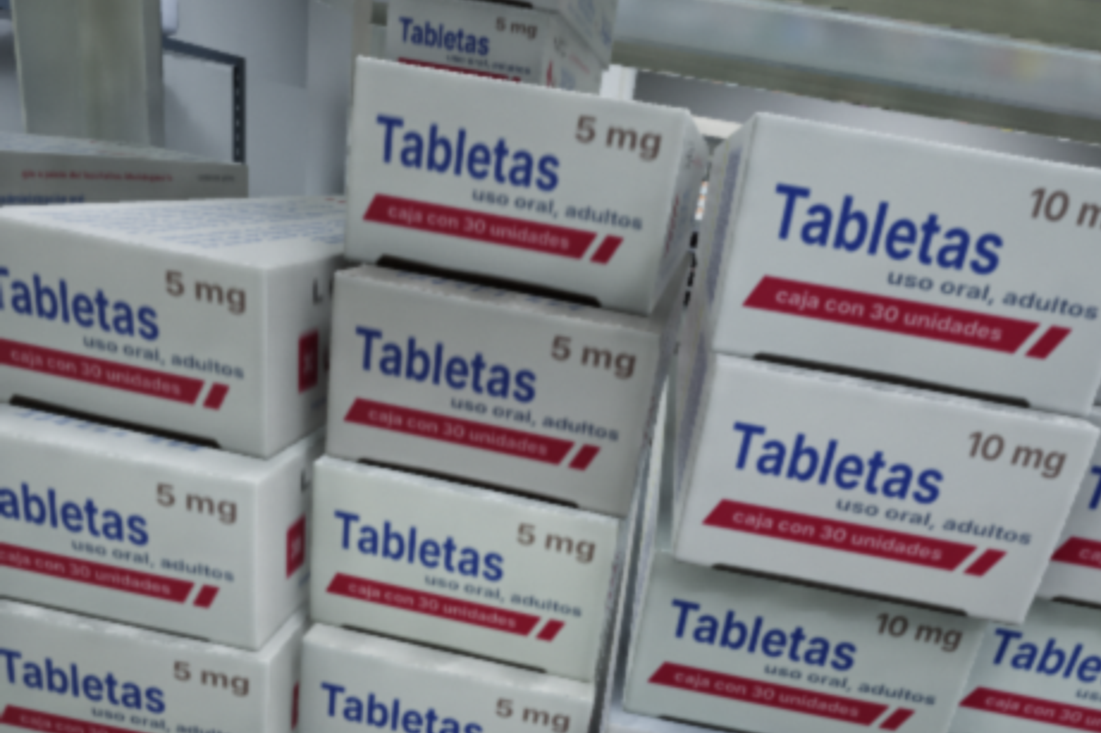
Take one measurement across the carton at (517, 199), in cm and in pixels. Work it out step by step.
Actual size ≈ 2.6 cm
Opposite edges: (502, 290), (536, 86)
Size in the image = √((536 − 502)² + (290 − 86)²) = 207 px
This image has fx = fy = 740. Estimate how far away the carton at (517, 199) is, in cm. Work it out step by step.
Distance = focal length × actual size ÷ size in the image = 740 × 2.6 ÷ 207 = 9.3 cm
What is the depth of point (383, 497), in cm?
10.0
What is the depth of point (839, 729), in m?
0.098
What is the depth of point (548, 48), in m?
0.194
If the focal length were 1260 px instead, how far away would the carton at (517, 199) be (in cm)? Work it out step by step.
Distance = focal length × actual size ÷ size in the image = 1260 × 2.6 ÷ 207 = 15.8 cm
